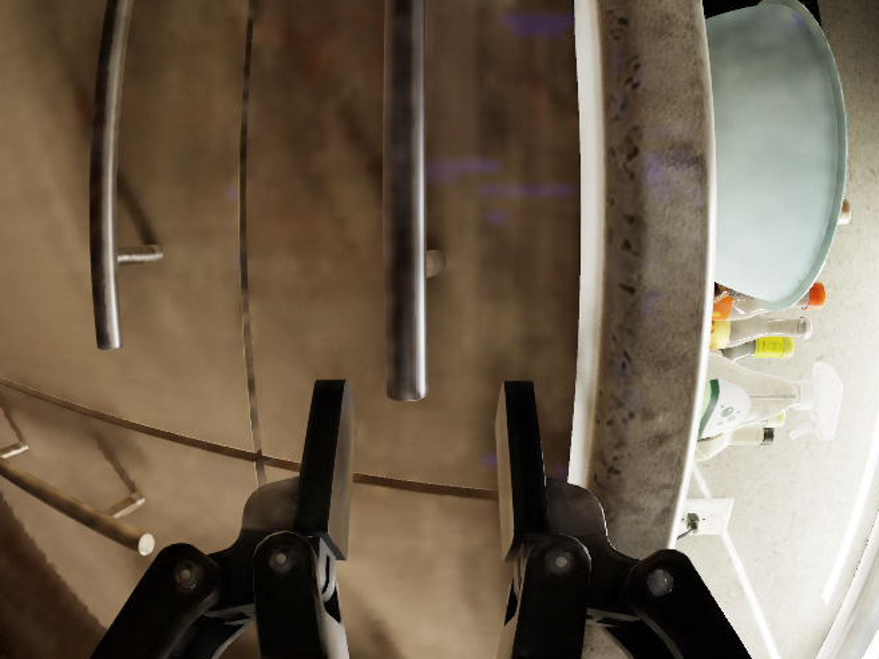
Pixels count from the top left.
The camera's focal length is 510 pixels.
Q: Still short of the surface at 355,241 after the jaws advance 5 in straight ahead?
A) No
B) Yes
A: A
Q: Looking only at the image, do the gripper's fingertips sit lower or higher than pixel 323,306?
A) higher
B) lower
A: B
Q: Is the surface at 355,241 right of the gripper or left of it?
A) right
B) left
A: B
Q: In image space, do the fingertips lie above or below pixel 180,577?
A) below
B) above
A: B
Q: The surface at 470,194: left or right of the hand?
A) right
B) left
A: A
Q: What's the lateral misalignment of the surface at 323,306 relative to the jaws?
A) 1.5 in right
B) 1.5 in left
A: B
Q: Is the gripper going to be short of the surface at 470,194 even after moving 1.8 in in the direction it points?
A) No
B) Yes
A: B
